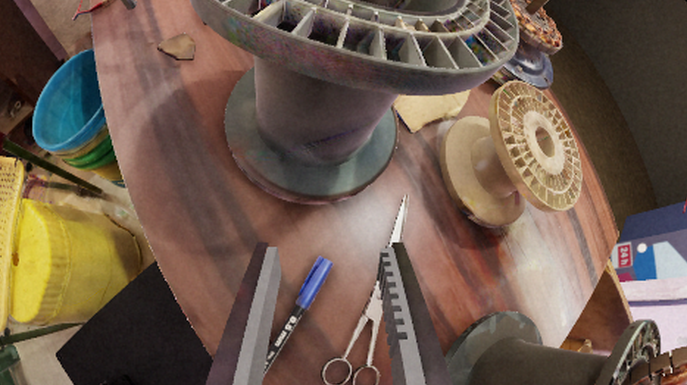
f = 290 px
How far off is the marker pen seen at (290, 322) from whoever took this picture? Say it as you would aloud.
Two hundred six millimetres
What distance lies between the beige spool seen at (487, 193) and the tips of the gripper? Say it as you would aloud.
Two hundred thirty-three millimetres
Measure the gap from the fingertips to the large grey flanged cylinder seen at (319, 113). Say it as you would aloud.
Ninety-three millimetres
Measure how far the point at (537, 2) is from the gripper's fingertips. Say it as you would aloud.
Four hundred seven millimetres
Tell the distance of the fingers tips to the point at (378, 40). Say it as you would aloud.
Seventy millimetres
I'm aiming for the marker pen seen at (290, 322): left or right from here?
Left
